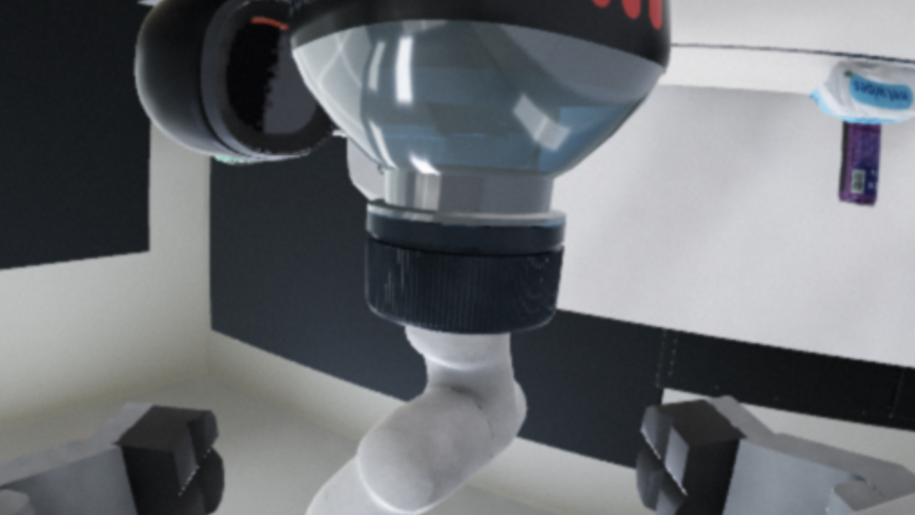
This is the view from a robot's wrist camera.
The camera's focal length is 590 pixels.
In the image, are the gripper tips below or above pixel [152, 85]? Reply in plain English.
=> In the image, the gripper tips are below pixel [152, 85].
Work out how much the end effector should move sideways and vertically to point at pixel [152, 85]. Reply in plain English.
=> Move 5.5 in left and 3.2 in up.
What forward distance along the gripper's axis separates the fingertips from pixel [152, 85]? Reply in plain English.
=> It's 7.7 in.
